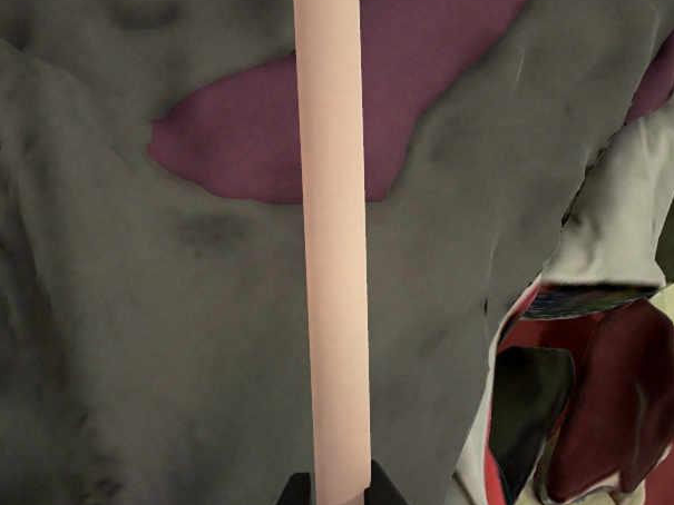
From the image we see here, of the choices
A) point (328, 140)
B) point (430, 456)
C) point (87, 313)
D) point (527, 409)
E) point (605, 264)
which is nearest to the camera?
point (328, 140)

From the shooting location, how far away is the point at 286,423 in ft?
0.756

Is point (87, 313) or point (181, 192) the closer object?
point (87, 313)

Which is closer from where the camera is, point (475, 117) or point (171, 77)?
point (171, 77)

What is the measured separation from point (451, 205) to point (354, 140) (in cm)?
21.0

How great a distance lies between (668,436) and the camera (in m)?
0.548

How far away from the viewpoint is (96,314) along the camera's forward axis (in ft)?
0.680

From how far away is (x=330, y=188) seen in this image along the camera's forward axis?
3.18 inches

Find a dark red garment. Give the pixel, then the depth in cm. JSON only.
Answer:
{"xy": [633, 427], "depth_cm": 51.0}

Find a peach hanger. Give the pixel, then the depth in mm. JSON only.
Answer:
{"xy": [326, 162], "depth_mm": 80}

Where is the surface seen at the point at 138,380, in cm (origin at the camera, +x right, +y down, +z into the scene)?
(-7.2, 4.7, 22.0)

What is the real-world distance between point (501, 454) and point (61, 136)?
35.8 cm

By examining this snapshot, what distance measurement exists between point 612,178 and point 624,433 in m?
0.237

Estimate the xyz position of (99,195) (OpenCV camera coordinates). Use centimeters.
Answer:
(-8.1, -2.0, 20.5)

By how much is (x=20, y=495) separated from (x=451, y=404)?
182mm

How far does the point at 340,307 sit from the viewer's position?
3.31 inches

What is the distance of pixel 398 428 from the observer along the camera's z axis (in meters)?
0.262

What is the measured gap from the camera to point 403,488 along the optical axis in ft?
0.846

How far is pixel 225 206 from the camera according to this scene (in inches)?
9.37
